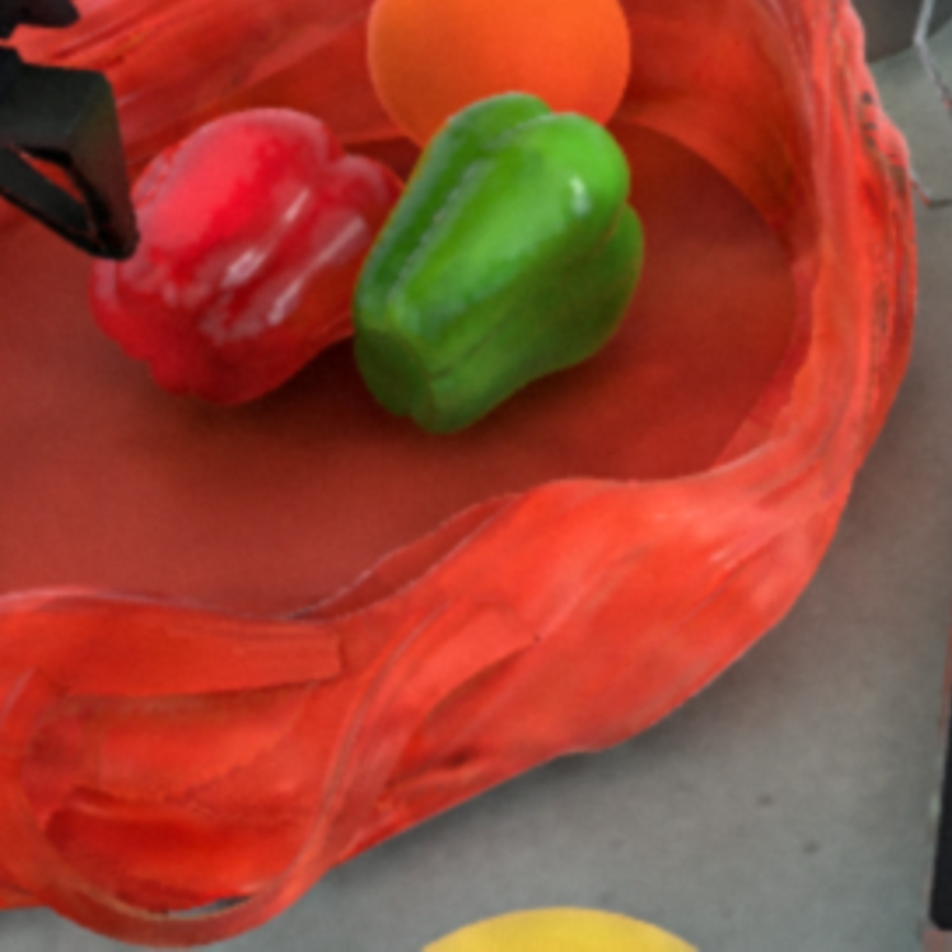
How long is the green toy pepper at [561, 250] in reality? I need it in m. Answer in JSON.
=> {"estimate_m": 0.090}
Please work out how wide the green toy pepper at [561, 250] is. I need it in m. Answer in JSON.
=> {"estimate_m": 0.064}
